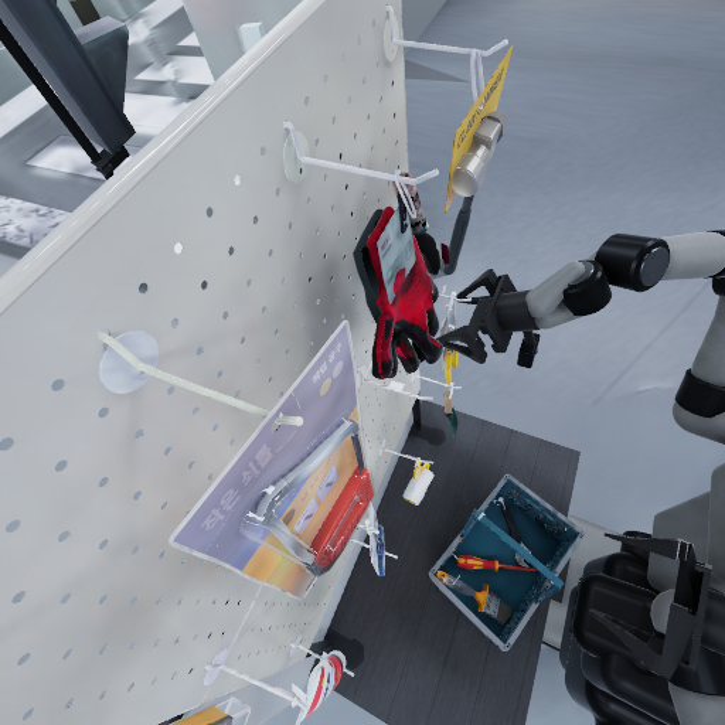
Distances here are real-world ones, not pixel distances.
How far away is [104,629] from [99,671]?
3.4 centimetres

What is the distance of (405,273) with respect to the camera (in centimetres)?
34.2

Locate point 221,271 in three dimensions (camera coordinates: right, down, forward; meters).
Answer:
(-0.086, -0.056, 0.248)

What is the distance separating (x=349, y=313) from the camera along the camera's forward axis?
1.475ft

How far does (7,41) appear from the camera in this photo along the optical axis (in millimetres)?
1133

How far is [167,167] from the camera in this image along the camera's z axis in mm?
195

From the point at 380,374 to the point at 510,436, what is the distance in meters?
0.920

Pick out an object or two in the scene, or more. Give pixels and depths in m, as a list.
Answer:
- teal basket (514, 589): 0.967 m
- paint roller (421, 473): 0.902 m
- hacksaw (238, 527): 0.198 m

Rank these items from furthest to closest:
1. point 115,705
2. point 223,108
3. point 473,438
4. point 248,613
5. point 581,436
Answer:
point 581,436, point 473,438, point 248,613, point 115,705, point 223,108

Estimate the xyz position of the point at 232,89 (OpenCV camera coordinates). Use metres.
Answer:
(-0.069, -0.146, 0.217)

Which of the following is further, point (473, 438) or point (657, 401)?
point (657, 401)

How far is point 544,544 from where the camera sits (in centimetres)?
100.7

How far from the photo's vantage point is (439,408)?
1240mm

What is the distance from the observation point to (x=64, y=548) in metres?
0.204

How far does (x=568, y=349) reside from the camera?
2232 millimetres

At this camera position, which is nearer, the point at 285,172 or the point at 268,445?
the point at 268,445

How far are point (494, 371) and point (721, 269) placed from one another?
5.624 feet

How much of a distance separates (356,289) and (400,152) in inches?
6.33
